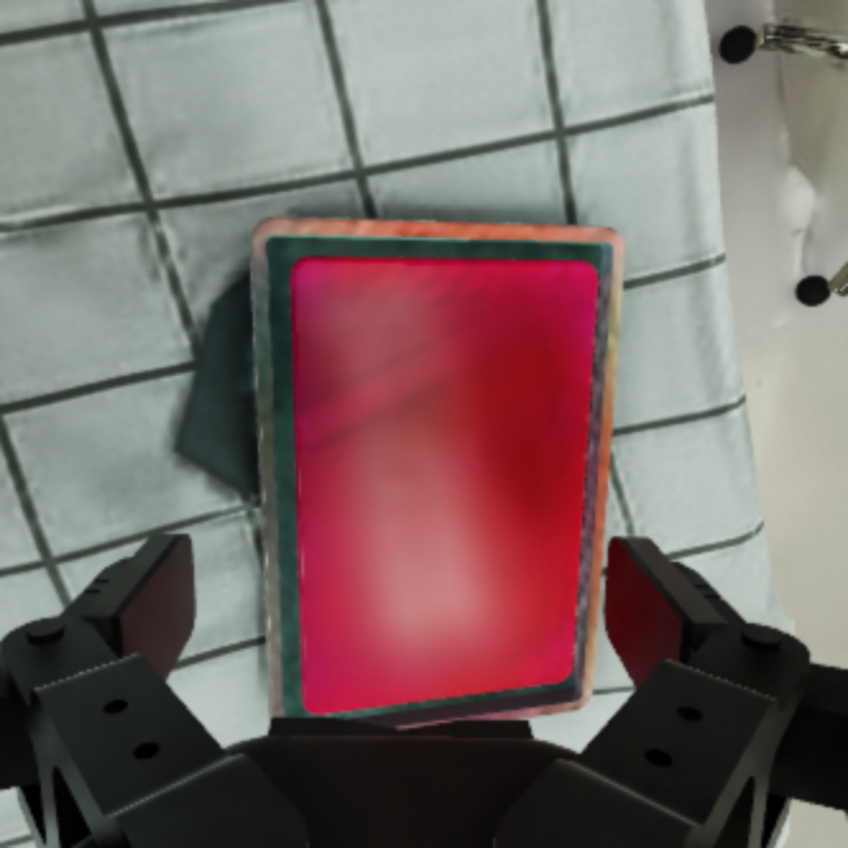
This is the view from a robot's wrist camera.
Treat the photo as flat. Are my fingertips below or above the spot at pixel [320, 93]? In the photo, the fingertips are below the spot at pixel [320, 93].
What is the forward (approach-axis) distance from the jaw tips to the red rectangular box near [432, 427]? 17 millimetres ahead.
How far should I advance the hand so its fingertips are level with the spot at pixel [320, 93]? Roughly 25 millimetres.
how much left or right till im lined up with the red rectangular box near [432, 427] 8 millimetres to the right or so.
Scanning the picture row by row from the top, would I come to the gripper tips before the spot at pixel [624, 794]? Yes.
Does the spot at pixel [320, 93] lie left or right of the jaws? It's left for the spot at pixel [320, 93].
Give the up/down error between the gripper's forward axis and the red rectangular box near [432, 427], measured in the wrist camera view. Around 27 millimetres up, I think.
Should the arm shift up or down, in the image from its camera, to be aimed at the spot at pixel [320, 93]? It has to go up to point at the spot at pixel [320, 93].
